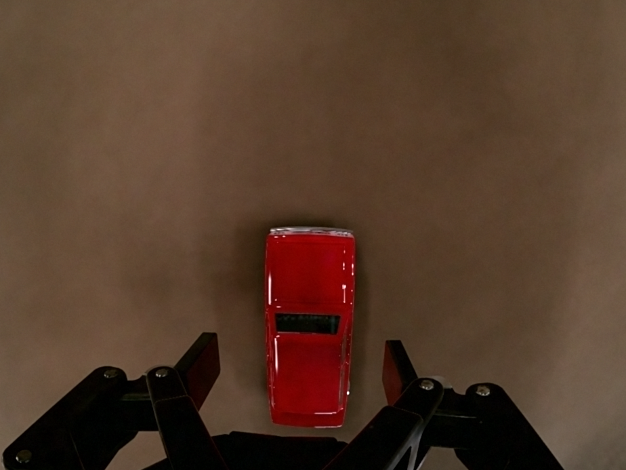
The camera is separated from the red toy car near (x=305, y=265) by 6.3 in.
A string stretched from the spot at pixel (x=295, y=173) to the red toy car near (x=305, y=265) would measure 2.0 in.
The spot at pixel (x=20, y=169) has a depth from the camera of 7.4 in.
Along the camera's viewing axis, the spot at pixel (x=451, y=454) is 8.1 in out.
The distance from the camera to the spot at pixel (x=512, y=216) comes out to 7.0 in.
